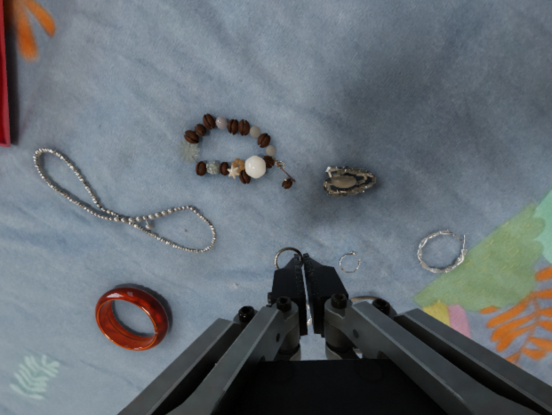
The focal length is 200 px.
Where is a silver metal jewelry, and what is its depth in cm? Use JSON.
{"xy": [338, 181], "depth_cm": 16.7}
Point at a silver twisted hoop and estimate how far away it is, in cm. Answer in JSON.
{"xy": [432, 235], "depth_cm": 17.8}
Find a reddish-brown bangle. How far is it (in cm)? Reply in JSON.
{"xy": [105, 320], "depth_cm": 21.5}
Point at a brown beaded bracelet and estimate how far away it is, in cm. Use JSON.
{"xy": [191, 142], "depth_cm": 16.5}
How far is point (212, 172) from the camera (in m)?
0.169
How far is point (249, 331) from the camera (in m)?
0.051
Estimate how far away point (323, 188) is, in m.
0.181
